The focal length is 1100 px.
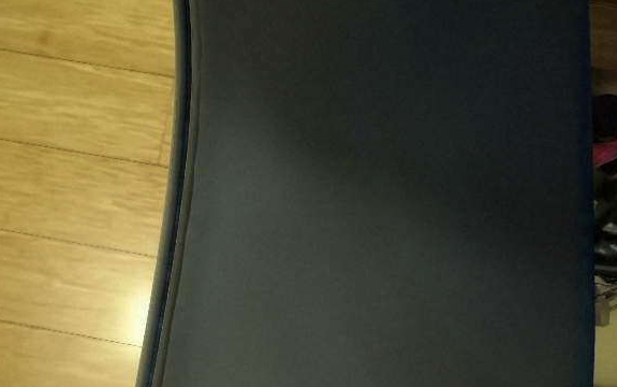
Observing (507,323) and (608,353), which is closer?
(507,323)

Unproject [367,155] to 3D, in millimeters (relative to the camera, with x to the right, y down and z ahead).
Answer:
(7, -5, 133)

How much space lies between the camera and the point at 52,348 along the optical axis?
1.673m

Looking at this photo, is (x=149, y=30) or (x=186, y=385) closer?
(x=186, y=385)

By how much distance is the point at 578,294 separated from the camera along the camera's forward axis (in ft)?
0.436

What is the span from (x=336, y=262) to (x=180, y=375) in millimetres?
23

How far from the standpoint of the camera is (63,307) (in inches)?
66.08

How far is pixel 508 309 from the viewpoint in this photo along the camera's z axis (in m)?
0.132

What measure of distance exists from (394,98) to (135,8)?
1634mm

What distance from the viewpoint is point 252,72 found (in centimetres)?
13.3

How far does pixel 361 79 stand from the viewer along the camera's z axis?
13.3 cm

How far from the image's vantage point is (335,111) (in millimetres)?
133

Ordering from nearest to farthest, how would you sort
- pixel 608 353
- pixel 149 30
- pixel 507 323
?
1. pixel 507 323
2. pixel 608 353
3. pixel 149 30

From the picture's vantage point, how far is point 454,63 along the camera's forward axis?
135 millimetres

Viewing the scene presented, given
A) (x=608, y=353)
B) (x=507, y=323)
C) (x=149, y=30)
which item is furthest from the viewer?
(x=149, y=30)

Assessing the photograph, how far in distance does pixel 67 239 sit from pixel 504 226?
1607 mm

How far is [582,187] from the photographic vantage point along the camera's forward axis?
0.444 feet

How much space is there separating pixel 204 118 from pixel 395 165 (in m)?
0.024

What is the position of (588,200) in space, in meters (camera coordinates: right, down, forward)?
(0.035, 0.001, 0.136)

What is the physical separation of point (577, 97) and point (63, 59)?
1.651 metres

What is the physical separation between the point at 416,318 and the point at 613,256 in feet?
2.224

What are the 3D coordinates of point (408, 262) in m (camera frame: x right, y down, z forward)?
(0.012, 0.008, 0.132)

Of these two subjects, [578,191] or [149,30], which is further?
[149,30]
